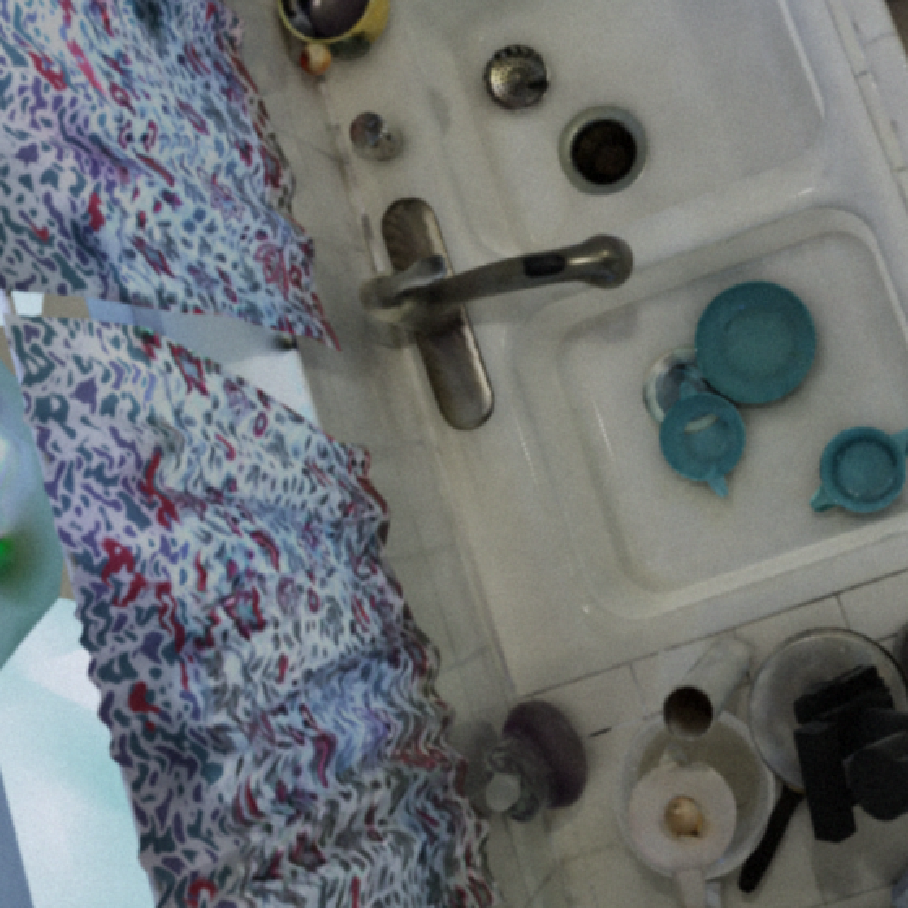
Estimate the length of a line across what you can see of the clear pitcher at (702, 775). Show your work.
Real size ≈ 17.4 cm
Edges: (656, 870), (732, 714)
Size in the image = √((732 - 656)² + (870 - 714)²) = 174 px
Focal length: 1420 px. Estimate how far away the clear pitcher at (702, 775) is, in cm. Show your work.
Depth = focal length × real size / size in the image = 1420 × 17.4 / 174 = 142.0 cm
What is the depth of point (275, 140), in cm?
127.3
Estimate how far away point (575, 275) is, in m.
1.340
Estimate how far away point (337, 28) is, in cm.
158.7
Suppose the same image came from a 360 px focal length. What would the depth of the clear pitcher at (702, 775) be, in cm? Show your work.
Depth = focal length × real size / size in the image = 360 × 17.4 / 174 = 36.0 cm
